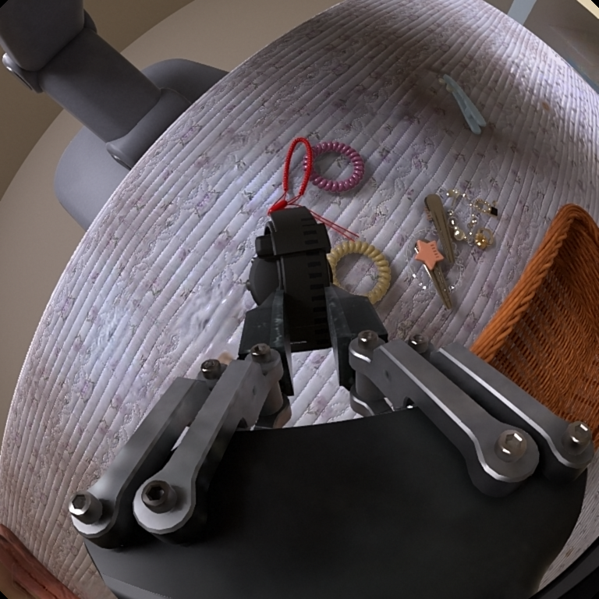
Report the depth value at the red cord bracelet at (x=281, y=207). 22.0 cm
Give me the range from the camera to the light blue hair clip at (x=472, y=117). 23.7 cm
Distance of the surface at (x=85, y=526) from the lens? 2.5 cm
Looking at this photo, would you say the purple coil hair tie at (x=360, y=165) is nearer to the camera than the surface at (x=363, y=368)? (yes/no) no
